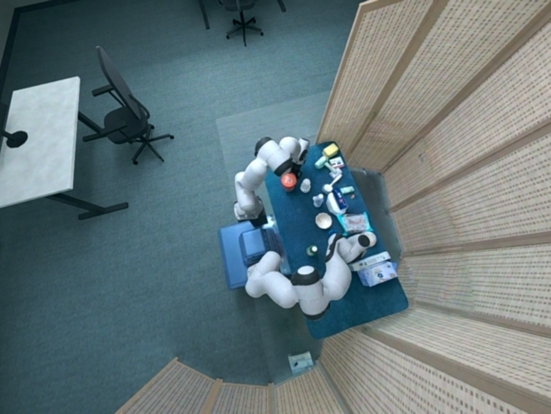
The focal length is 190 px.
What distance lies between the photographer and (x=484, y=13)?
0.91 metres

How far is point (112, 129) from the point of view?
198.6 cm

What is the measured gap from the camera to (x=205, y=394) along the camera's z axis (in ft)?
5.24

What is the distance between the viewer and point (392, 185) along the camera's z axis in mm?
2165

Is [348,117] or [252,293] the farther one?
[348,117]

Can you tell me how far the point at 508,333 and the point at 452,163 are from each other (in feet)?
3.50

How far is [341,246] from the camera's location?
103.5 centimetres

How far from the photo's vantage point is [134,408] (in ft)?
4.09

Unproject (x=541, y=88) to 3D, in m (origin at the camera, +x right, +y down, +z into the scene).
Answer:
(1.260, -0.556, 0.881)

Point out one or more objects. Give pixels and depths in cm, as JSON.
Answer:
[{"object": "tissue pack", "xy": [384, 272], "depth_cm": 124.2}]

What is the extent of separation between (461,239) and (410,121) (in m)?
1.00

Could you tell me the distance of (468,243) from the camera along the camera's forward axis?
1.31 metres

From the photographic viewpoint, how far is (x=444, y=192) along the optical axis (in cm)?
144.6

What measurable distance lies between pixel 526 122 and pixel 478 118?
28.6 cm

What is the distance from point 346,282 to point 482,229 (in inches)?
44.48

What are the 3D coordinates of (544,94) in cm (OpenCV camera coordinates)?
(125.8, -52.2, 87.0)

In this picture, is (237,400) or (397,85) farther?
(237,400)

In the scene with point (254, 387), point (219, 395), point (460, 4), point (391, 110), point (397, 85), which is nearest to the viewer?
point (460, 4)
